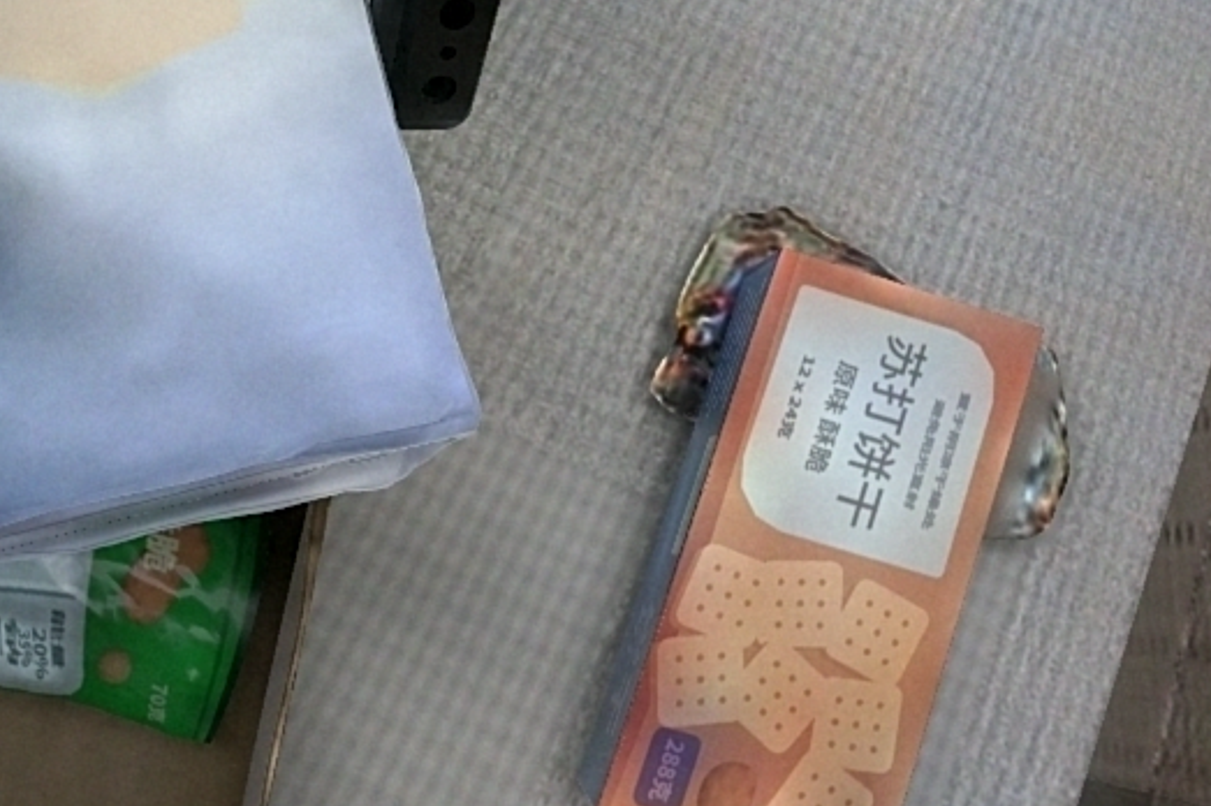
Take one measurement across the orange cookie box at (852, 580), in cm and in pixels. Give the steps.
Physical span: about 10.4 cm
Edges: (662, 522), (960, 613)
Apparent span = sqrt((960 - 662)^2 + (613 - 522)^2) = 312 px
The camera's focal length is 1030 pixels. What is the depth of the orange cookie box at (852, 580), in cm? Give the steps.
Depth = focal length * physical span / apparent span = 1030 * 10.4 / 312 = 34.3 cm
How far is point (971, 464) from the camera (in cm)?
36.1
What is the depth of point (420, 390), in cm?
15.8
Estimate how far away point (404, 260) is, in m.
0.16
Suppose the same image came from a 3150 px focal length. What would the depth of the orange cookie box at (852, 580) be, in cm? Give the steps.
Depth = focal length * physical span / apparent span = 3150 * 10.4 / 312 = 105.0 cm
